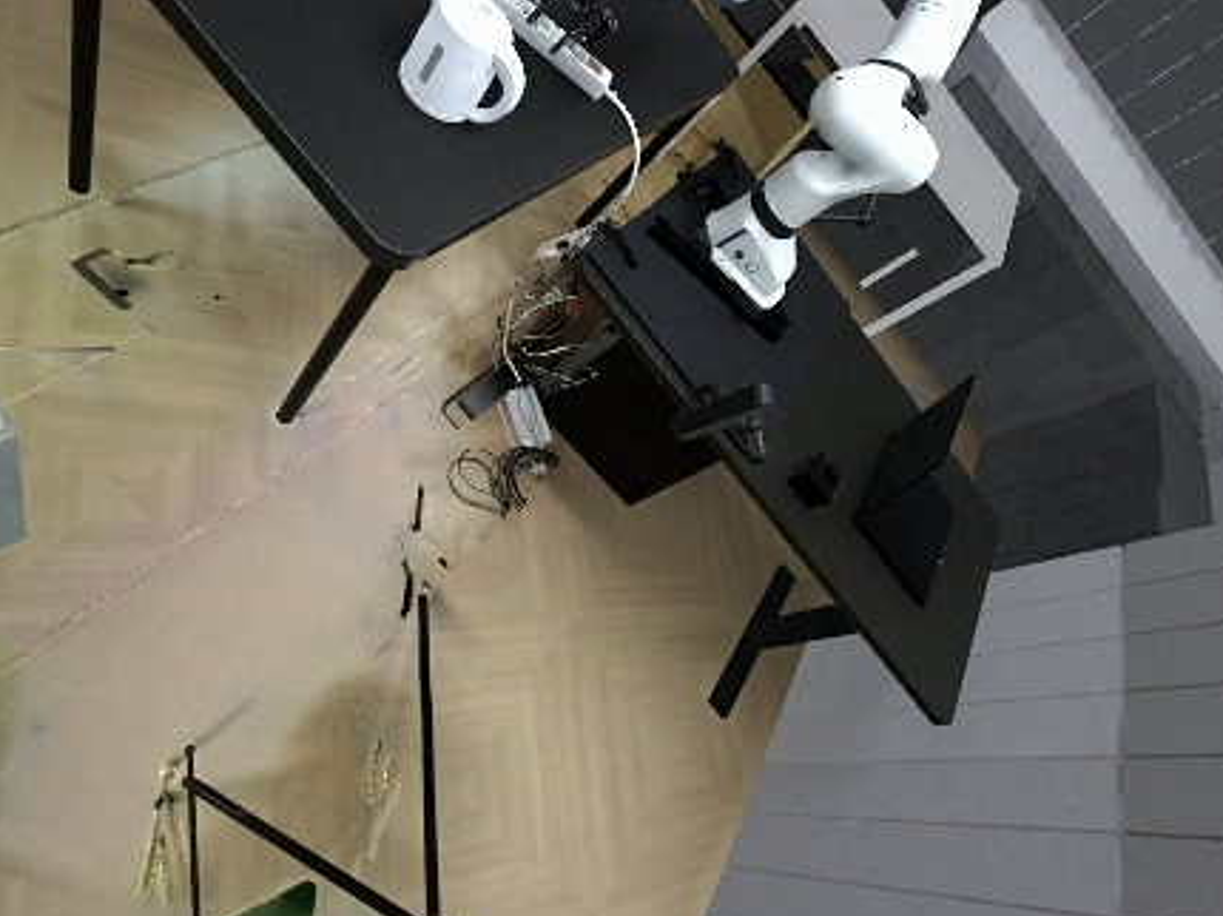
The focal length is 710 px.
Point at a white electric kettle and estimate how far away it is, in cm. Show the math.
Location: (447, 86)
Edges: (415, 38), (522, 77)
Apparent size = sqrt((522 - 415)^2 + (77 - 38)^2) = 114 px
Actual size ≈ 17.5 cm
Depth = focal length * actual size / apparent size = 710 * 17.5 / 114 = 109.0 cm
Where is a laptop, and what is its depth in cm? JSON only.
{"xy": [911, 536], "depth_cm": 156.6}
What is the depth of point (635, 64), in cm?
158.0
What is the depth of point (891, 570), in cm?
150.1
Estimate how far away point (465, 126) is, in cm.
120.9
